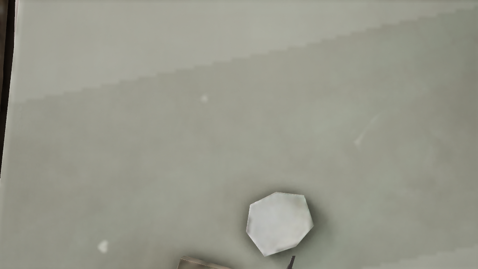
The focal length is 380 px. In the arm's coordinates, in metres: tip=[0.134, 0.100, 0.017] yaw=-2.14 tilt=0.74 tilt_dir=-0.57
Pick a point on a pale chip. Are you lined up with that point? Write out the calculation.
Pale chip: at (276, 222)
Spot straight below the gripper: (249, 261)
Gap right in the picture ≈ 0.011 m
Gap up in the picture ≈ 0.014 m
Picture right, in the arm's axes = (cos(yaw), sin(yaw)) = (cos(-2.14), sin(-2.14)) = (-0.539, -0.842)
Picture up, in the arm's axes = (-sin(yaw), cos(yaw)) = (0.842, -0.539)
Move = gap right × picture right + gap up × picture up = 0.011 × (-0.539, -0.842) + 0.014 × (0.842, -0.539) = (0.006, -0.017) m
New position = tip + move = (0.134, 0.100) + (0.006, -0.017) = (0.140, 0.083) m
Distance to move = √(0.006² + (-0.017)²) = 0.018 m
Lined up (within 0.02 m)? 0.018 < 0.02, so yes
